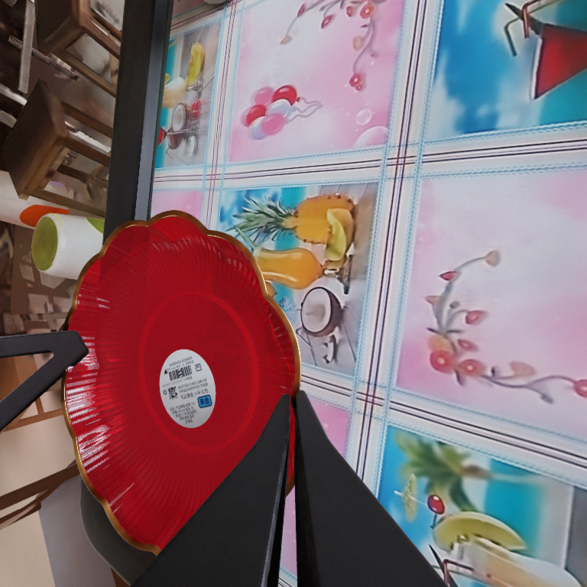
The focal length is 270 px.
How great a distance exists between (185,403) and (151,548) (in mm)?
65

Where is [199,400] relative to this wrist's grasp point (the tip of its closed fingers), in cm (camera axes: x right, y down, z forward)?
(-5.2, 1.6, 4.5)

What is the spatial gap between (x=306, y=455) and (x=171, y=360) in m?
0.125

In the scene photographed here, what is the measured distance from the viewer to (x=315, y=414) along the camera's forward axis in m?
0.084

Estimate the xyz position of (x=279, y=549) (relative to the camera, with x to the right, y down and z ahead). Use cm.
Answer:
(-0.4, 7.2, 7.7)

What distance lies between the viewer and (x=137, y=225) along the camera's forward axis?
0.467 feet

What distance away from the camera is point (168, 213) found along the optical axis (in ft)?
0.432

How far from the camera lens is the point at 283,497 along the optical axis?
0.280ft

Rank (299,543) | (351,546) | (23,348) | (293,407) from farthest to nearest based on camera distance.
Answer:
(23,348) → (293,407) → (299,543) → (351,546)

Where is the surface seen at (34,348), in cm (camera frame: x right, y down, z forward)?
(-14.8, 3.2, 15.6)

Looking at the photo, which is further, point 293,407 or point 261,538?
point 293,407

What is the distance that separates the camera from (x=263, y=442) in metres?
0.073

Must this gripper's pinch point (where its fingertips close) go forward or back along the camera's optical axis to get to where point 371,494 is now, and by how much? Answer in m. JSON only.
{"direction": "back", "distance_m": 0.055}

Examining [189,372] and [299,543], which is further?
[189,372]

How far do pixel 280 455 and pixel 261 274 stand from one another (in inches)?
2.47

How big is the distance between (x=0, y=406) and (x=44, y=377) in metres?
0.021

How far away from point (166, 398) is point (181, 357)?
2.9 centimetres

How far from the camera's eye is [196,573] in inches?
1.56

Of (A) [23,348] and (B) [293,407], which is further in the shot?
(A) [23,348]

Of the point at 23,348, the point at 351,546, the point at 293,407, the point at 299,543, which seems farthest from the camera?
the point at 23,348

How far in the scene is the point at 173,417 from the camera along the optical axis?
6.37 inches

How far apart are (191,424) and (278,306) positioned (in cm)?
10.1

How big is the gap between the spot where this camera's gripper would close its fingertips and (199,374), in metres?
0.070

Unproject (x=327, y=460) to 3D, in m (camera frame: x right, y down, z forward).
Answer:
(0.008, 0.038, 0.062)

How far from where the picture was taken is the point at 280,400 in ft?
0.326

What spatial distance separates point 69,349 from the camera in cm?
16.7

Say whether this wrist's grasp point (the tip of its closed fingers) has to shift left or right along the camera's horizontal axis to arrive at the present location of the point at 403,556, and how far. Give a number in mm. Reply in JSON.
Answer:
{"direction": "right", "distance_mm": 16}
